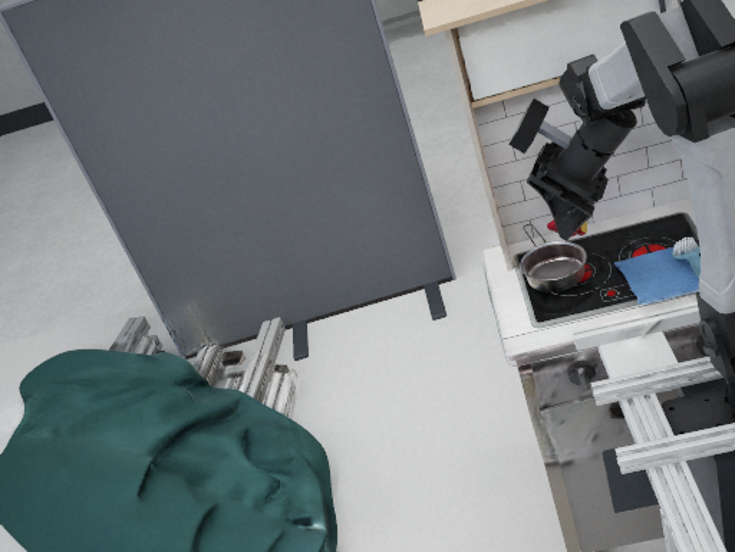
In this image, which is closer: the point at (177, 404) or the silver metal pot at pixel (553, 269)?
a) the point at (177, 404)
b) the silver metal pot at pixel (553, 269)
b
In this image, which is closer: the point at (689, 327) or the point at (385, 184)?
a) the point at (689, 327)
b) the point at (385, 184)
a
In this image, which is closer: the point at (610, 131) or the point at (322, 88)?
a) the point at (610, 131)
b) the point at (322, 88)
a
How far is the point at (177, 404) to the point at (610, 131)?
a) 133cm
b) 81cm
a
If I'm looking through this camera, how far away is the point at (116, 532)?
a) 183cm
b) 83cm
a
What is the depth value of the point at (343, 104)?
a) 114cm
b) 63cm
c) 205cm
c
